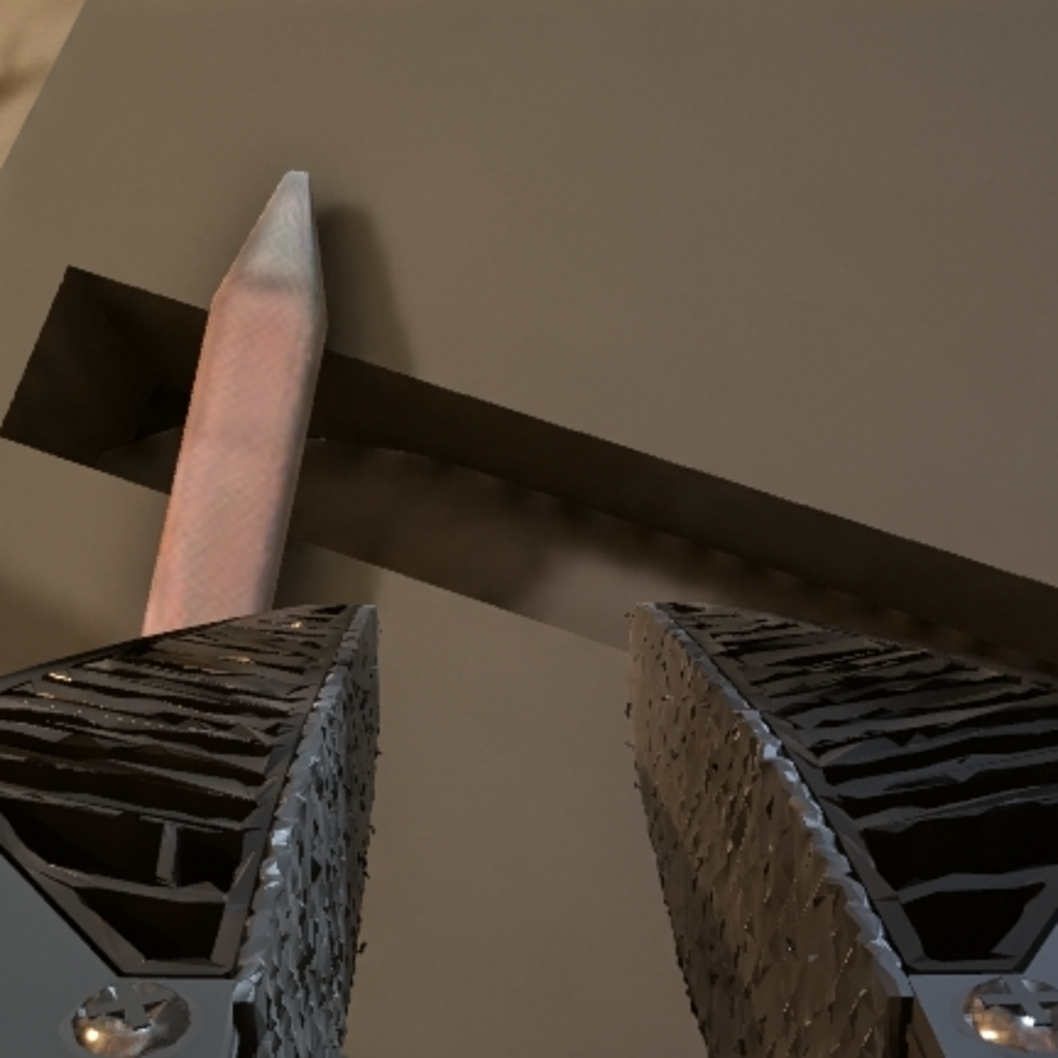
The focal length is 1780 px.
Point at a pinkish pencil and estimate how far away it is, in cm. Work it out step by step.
Location: (251, 473)
Edge pixels: (191, 397), (308, 422)
Span in the image = sqrt((308 - 191)**2 + (422 - 397)**2) = 120 px
Real span ~ 1.7 cm
Depth = focal length * real span / span in the image = 1780 * 1.7 / 120 = 25.2 cm
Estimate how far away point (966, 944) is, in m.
0.082
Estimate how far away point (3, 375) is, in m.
0.261
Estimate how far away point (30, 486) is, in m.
0.257
